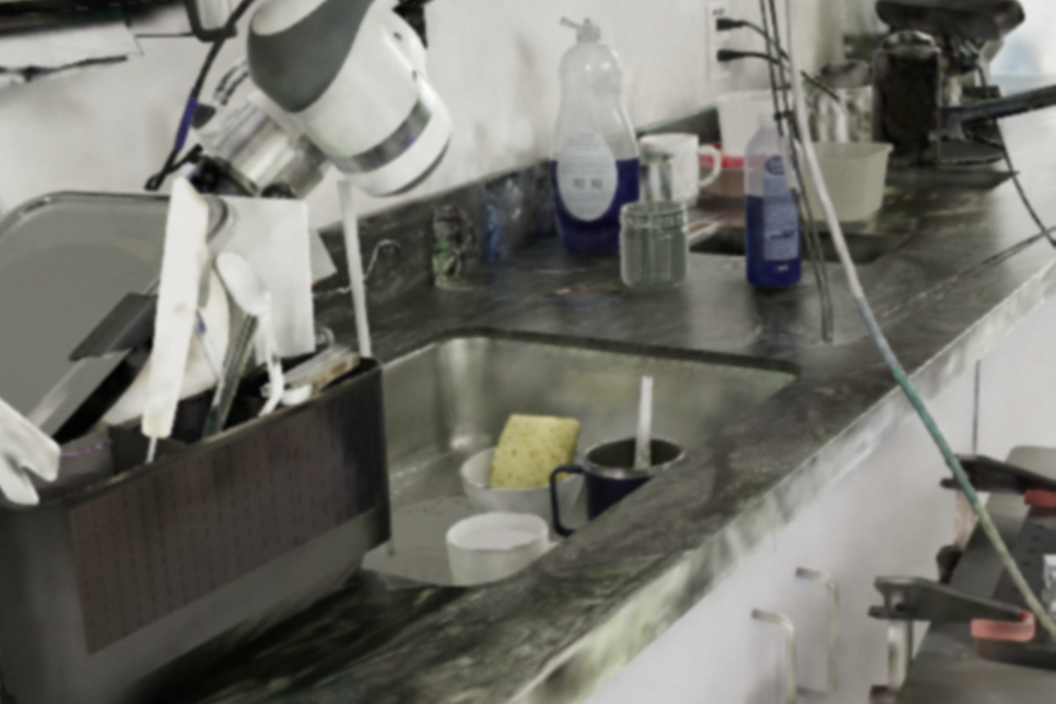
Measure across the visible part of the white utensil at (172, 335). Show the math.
Physical size ≈ 12.9 cm
Opposite edges: (160, 438), (191, 186)
Size in the image = √((191 - 160)² + (438 - 186)²) = 254 px
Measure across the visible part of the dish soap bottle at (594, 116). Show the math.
Physical size ≈ 24.4 cm
Opposite edges: (594, 42), (594, 252)
Size in the image = 252 - 42 = 210 px
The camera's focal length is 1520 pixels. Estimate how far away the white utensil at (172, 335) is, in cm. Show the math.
Depth = focal length × physical size / size in the image = 1520 × 12.9 / 254 = 77.2 cm
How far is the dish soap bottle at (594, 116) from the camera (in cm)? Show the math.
Depth = focal length × physical size / size in the image = 1520 × 24.4 / 210 = 176.6 cm
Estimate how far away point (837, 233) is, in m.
0.654
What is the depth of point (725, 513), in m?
1.039
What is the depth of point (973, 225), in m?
1.823
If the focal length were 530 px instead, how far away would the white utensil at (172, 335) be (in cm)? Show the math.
Depth = focal length × physical size / size in the image = 530 × 12.9 / 254 = 26.9 cm
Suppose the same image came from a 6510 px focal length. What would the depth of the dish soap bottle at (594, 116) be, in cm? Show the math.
Depth = focal length × physical size / size in the image = 6510 × 24.4 / 210 = 756.4 cm
